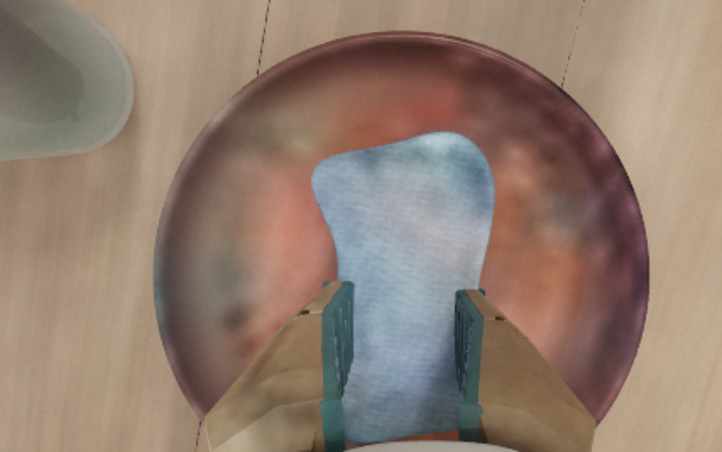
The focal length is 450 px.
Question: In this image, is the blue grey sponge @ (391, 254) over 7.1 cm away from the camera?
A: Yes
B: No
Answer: A

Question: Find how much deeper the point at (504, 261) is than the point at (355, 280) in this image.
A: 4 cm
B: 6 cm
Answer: A

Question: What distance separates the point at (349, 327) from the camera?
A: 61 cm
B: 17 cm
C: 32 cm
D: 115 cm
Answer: B

